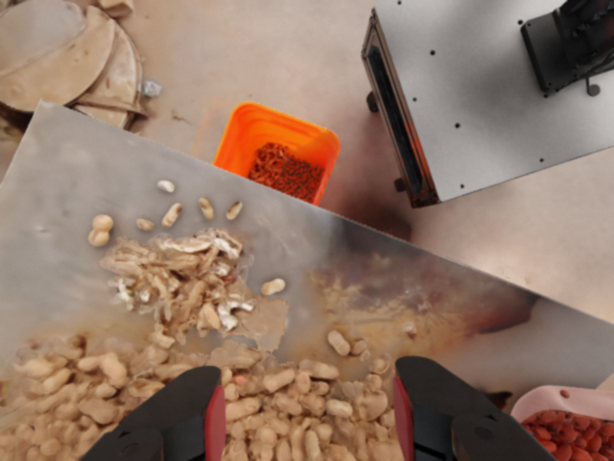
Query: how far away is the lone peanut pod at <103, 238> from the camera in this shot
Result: Around 28.1 cm
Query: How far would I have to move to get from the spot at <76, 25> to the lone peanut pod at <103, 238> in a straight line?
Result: Around 135.4 cm
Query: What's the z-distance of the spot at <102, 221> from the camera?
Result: Around 27.8 cm
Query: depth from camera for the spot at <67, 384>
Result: Around 28.6 cm
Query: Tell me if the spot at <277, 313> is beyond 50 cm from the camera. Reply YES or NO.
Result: NO
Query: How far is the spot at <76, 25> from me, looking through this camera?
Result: Around 105.9 cm
